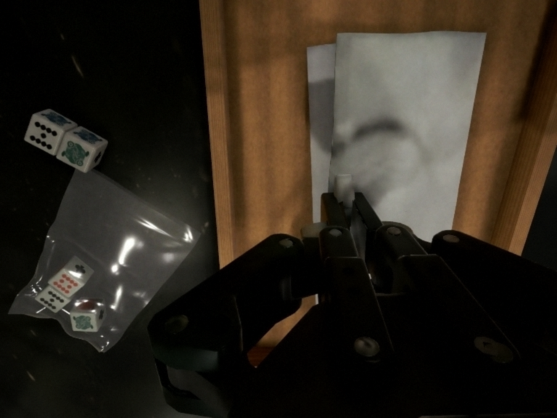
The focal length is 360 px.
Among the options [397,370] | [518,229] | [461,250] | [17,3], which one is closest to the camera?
[397,370]

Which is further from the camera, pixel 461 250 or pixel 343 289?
pixel 461 250

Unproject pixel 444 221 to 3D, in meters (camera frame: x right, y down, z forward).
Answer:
(0.096, 0.007, 0.207)

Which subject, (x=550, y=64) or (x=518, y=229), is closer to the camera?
(x=550, y=64)

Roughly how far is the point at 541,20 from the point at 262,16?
13.1cm

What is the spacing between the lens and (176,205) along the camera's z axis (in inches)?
8.43

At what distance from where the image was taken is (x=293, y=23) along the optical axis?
0.168 meters

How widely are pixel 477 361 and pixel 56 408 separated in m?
0.325

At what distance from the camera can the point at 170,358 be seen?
86mm

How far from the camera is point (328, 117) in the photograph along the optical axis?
0.605 feet

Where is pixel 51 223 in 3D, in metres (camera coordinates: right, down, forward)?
(-0.137, 0.009, 0.217)

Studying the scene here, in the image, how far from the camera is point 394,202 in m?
0.182

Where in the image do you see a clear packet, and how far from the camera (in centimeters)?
(95,265), 21.1 centimeters

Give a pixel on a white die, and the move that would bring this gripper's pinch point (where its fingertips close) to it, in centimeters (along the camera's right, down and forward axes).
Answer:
[48, 130], offset (-14.4, -4.0, 0.3)

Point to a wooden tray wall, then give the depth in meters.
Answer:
[224,192], 0.184 meters

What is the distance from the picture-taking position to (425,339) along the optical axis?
0.086 m

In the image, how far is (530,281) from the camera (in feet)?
0.341

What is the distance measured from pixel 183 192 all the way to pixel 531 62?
19.4 centimetres

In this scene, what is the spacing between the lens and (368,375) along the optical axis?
0.073 metres

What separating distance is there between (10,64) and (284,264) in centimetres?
17.5
